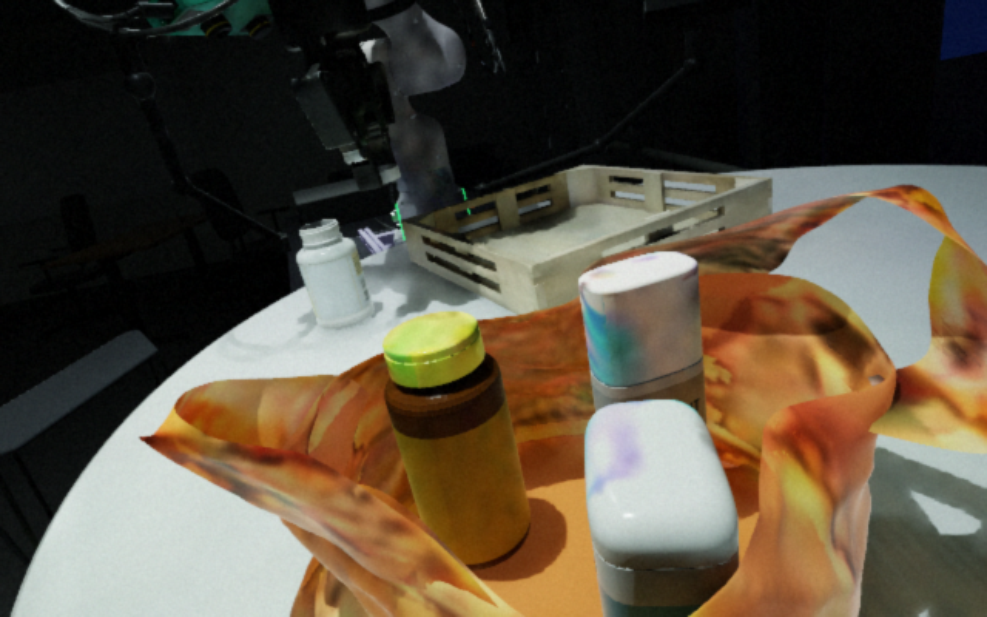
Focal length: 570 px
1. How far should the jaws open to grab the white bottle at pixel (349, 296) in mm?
56 millimetres
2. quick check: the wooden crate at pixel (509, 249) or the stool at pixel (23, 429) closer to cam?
the wooden crate
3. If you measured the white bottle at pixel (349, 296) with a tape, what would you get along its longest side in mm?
105 millimetres
